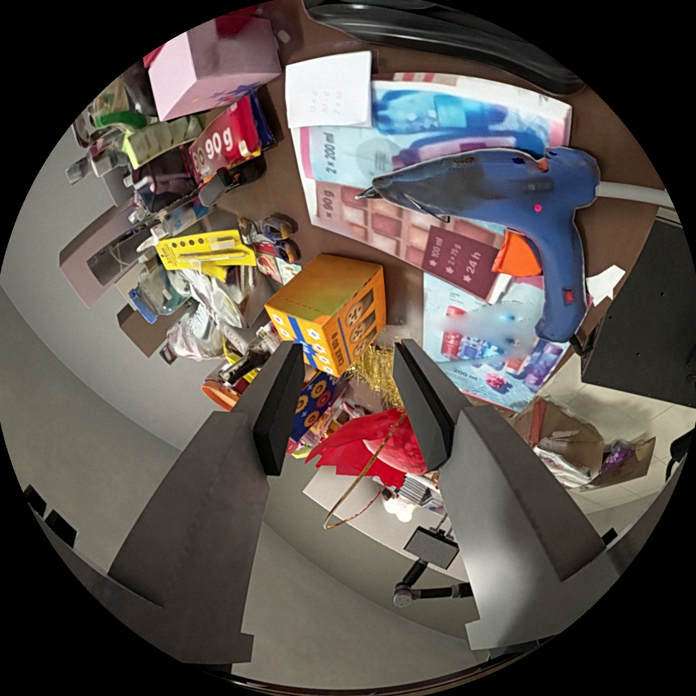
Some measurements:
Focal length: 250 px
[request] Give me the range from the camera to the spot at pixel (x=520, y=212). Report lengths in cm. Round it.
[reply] About 11 centimetres.
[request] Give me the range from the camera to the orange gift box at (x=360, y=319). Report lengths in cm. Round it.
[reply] About 27 centimetres.
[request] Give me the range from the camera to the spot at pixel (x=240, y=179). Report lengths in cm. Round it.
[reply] About 23 centimetres.
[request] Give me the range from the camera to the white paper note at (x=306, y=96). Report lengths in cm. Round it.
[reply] About 14 centimetres.
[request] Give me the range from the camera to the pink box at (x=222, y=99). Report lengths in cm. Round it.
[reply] About 14 centimetres.
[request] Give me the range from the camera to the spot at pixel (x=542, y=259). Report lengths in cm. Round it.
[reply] About 14 centimetres.
